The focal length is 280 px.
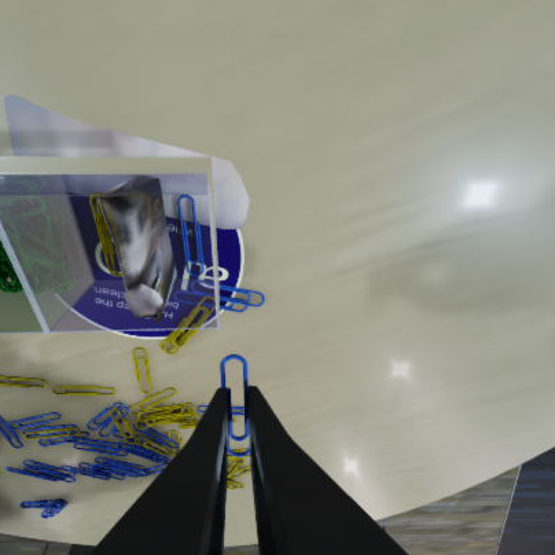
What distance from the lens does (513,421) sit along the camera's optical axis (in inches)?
11.96

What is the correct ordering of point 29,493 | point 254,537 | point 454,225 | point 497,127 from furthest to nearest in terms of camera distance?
1. point 254,537
2. point 29,493
3. point 454,225
4. point 497,127

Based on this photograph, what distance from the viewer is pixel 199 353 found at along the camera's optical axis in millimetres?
210

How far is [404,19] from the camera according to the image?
0.138 m

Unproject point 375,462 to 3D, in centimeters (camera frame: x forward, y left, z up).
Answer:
(31.4, -10.2, -20.4)

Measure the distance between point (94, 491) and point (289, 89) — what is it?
16.25 inches

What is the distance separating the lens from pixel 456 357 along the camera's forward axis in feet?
0.815

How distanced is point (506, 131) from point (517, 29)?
0.139 ft

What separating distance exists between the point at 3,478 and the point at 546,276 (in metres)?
0.514

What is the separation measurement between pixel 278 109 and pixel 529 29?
117mm

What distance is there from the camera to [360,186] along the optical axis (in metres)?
0.169

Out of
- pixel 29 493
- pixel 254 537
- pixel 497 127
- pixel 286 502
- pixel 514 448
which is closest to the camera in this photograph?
pixel 286 502

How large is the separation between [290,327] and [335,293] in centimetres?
4.1

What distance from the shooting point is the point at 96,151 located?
0.455 ft

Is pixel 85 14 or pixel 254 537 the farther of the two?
pixel 254 537

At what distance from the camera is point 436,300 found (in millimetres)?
216

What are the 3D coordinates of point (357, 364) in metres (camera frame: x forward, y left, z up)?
(0.238, -0.061, -0.073)

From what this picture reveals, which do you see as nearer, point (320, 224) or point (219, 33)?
point (219, 33)

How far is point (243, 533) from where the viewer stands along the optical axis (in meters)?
0.368

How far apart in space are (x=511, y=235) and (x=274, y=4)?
0.615 ft

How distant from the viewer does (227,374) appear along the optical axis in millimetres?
224

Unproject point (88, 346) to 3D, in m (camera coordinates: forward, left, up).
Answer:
(0.193, 0.143, -0.053)

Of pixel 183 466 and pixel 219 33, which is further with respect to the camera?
pixel 219 33
